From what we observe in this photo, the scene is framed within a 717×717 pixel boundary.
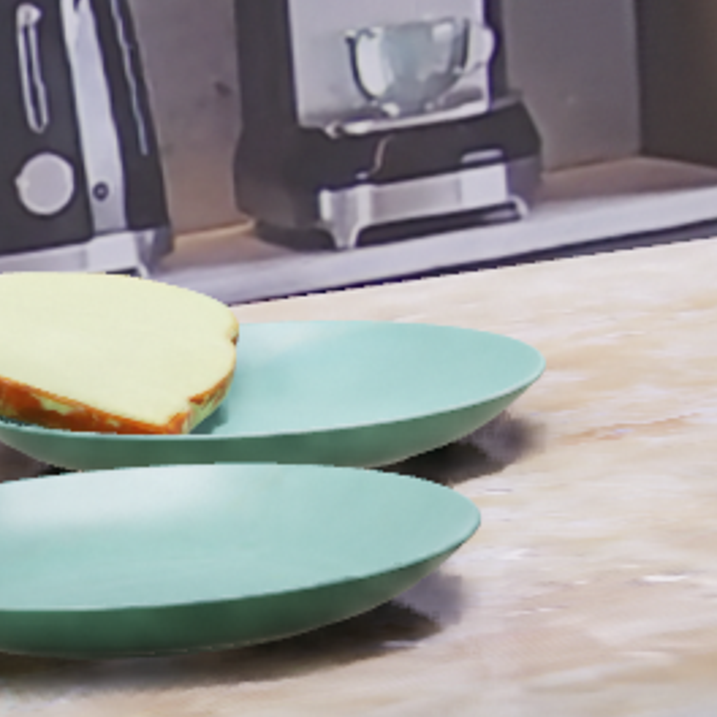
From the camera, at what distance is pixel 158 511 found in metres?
1.86

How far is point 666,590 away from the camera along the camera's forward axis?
1783mm

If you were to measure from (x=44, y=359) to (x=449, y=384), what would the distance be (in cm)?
12.6

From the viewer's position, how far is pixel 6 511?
6.092 ft

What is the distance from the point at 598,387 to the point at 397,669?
0.37 meters

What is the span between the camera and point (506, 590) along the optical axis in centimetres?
179.4

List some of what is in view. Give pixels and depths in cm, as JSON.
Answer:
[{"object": "empty green plate", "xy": [109, 528], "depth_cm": 185.9}]

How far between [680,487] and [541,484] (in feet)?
0.14

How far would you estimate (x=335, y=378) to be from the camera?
6.758 ft

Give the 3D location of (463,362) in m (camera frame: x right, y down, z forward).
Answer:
(0.032, 0.001, 2.039)

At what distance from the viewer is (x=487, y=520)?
1.88m

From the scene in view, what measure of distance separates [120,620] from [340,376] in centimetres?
36.5

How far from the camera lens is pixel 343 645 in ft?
5.71

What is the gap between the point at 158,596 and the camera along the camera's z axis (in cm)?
179.5

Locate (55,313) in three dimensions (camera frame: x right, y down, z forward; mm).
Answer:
(-92, -14, 2049)
